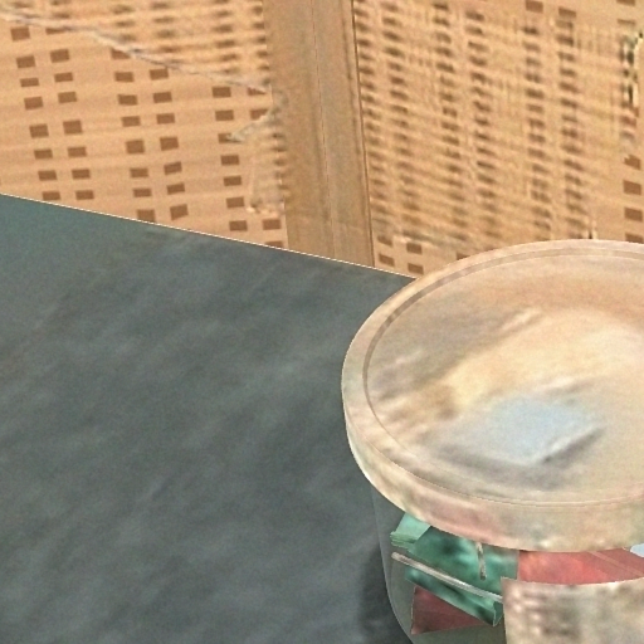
Depth-wise, pixel (x=629, y=15) or pixel (x=613, y=642): which comes first?

pixel (x=613, y=642)

Estimate the distance between the camera and pixel (x=476, y=155).

138 cm

How far off is pixel (x=518, y=364) from whoever took this picture?

48 cm

What's the range from the camera to pixel (x=588, y=108)?

130 cm

What's the camera's distance to pixel (x=469, y=132)?

137 cm

What's the distance from my viewpoint to pixel (x=352, y=108)?

142 cm

